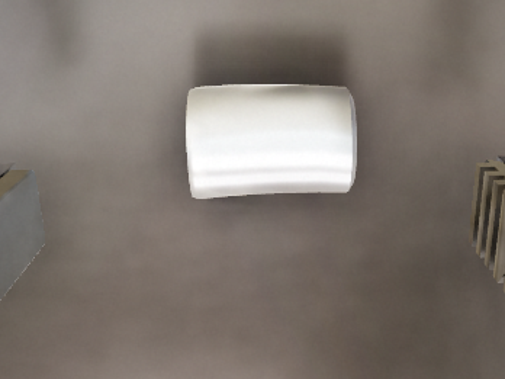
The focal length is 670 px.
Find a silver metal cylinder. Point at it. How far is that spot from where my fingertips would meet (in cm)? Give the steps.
Where the fingertips would meet: at (260, 202), depth ≈ 9.8 cm
Silver metal cylinder: at (264, 138), depth ≈ 11.1 cm
Forward = object depth - fingertip depth = 11.1 - 9.8 = 1.3 cm
Right of the fingertips ≈ 0.0 cm
Down from the fingertips ≈ -1.1 cm
Straight-line distance = √(forward² + right² + down²) = √(1.3² + 0.0² + (-1.1)²) = 1.7 cm
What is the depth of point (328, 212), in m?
0.133
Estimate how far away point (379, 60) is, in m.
0.128
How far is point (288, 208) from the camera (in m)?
0.132
